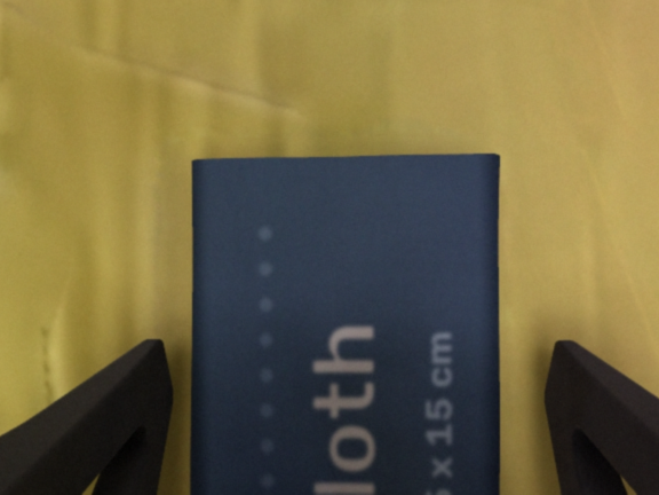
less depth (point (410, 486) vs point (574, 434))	point (574, 434)
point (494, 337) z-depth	12 cm
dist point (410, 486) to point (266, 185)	6 cm
